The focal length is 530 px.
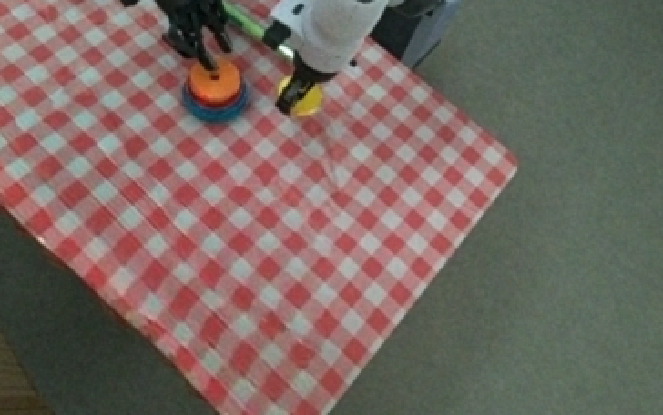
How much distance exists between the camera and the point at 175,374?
1.462 m

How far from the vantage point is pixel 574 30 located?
214.2cm

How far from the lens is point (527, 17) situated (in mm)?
2122

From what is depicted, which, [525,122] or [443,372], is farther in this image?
[525,122]

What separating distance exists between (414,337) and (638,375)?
0.741m

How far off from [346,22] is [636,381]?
1.608m

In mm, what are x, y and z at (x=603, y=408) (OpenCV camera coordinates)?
(836, 614, 1633)

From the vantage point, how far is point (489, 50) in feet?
6.661

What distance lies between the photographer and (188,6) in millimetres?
822

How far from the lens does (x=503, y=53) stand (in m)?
2.036

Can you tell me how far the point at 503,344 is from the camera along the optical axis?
1.646m

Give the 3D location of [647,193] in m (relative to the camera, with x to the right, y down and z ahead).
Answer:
(1.164, -0.053, 1.928)

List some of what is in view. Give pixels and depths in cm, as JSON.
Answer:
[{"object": "orange ring disc", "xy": [230, 86], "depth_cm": 91.5}]

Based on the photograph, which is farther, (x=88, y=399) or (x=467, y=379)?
(x=467, y=379)

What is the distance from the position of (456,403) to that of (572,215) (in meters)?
0.779

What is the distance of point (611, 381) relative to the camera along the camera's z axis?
1.666m

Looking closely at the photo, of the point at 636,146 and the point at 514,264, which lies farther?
the point at 636,146

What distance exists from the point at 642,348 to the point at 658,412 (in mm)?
190
